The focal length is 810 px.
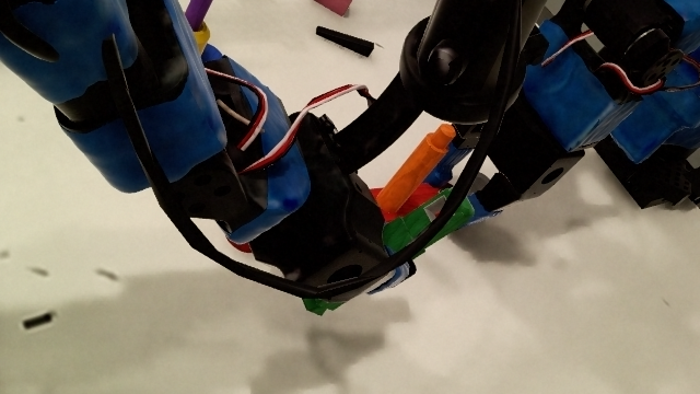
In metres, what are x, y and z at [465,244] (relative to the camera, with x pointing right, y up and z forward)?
(0.074, -0.031, 0.518)

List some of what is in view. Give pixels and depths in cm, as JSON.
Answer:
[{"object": "wedge", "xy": [351, 41], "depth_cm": 58.7}, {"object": "orange peg", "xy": [419, 158], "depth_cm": 44.8}]

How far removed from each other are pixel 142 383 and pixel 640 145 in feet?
1.431

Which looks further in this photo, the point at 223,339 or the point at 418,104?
the point at 223,339

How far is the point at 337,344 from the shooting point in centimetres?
41.6

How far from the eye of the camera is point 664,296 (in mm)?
594

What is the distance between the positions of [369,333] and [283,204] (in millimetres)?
183

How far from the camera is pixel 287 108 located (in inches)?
20.30

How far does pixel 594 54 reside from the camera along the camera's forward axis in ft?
1.423

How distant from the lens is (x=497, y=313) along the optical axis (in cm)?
49.1

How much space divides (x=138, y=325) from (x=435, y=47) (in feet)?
0.647

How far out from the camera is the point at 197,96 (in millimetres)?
209

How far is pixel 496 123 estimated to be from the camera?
223 millimetres

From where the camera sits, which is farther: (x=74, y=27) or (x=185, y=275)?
(x=185, y=275)

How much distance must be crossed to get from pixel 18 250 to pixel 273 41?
0.253 metres

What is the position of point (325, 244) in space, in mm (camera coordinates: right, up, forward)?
(-9, -17, 294)

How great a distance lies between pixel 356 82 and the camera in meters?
0.572

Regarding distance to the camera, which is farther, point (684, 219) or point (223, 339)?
point (684, 219)
